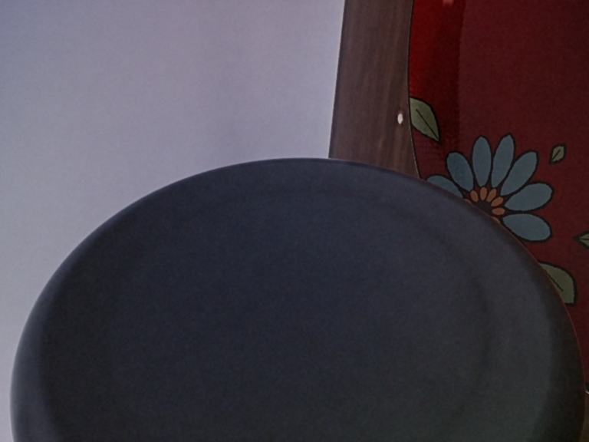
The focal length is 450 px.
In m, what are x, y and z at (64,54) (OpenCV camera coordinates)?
(-0.149, -0.108, 0.292)

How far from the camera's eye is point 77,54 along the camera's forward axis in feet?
0.964

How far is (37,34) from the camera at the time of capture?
0.930 feet

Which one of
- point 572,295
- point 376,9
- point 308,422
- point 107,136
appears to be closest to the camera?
point 308,422

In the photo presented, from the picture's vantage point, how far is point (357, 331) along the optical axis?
0.041 meters

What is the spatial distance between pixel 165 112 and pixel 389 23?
17.6 cm

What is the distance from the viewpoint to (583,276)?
10.4 cm

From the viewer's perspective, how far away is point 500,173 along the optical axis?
13.2 centimetres

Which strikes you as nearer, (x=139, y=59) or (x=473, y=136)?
(x=473, y=136)

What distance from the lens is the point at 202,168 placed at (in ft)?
1.151

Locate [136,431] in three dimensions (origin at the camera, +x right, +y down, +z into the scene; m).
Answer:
(-0.012, 0.016, 0.034)

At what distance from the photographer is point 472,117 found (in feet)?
0.465

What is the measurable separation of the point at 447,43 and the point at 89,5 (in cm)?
23.7

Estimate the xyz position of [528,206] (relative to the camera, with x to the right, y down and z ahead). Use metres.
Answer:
(0.063, -0.004, 0.122)

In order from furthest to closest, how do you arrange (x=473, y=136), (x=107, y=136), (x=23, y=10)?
(x=107, y=136), (x=23, y=10), (x=473, y=136)

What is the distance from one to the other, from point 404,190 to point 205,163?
0.306m

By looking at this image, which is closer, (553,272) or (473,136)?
(553,272)

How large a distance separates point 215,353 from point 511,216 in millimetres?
111

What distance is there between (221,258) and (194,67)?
0.293 metres

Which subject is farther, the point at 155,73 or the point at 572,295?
the point at 155,73

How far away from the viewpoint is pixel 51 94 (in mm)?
302

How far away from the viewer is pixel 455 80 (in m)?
0.146

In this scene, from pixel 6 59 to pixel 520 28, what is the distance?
299mm
